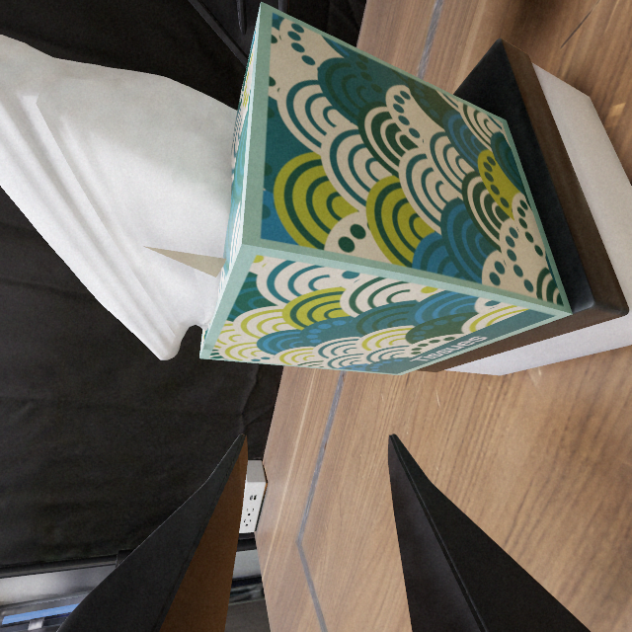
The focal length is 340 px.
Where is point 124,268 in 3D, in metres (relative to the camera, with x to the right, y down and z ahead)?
(-0.069, -0.017, 0.122)

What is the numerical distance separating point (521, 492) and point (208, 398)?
23.98 inches

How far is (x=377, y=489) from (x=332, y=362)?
9.72 inches

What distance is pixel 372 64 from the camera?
0.141 metres

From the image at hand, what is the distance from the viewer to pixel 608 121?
0.671 feet

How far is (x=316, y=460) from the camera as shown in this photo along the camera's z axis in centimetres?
52.5

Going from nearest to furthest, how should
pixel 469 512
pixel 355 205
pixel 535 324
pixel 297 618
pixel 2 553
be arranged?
1. pixel 355 205
2. pixel 535 324
3. pixel 469 512
4. pixel 297 618
5. pixel 2 553

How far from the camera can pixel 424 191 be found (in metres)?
0.118

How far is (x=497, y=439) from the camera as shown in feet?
0.802

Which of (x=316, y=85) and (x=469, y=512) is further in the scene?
(x=469, y=512)

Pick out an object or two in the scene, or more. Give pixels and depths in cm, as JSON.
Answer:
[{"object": "black box lid", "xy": [602, 295], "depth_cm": 12.9}, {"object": "teal patterned tissue box", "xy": [390, 238], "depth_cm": 10.3}]

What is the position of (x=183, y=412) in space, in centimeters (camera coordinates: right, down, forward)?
(-27.7, 20.0, 70.0)

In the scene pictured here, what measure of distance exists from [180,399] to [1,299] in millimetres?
338

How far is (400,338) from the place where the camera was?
15.5 cm

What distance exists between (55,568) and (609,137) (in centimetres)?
107.4

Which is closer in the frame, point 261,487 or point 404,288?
point 404,288

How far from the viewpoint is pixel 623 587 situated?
169mm

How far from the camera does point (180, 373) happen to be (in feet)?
2.211
